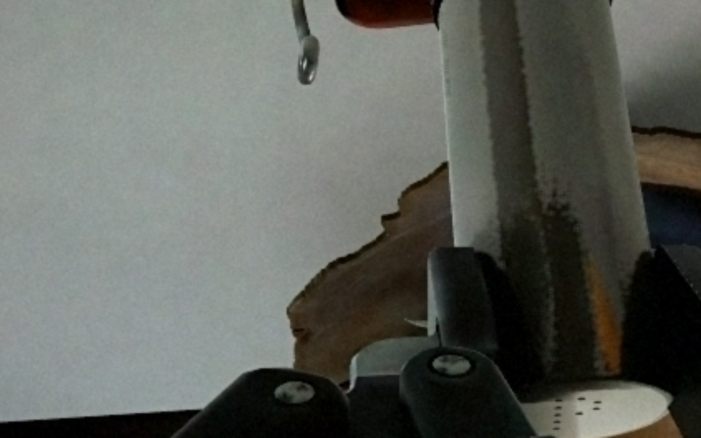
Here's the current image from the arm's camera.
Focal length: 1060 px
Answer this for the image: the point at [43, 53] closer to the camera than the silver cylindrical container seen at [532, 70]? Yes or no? no
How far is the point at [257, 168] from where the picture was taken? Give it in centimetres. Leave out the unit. 41.8
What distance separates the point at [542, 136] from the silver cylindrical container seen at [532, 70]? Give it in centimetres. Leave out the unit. 1.3
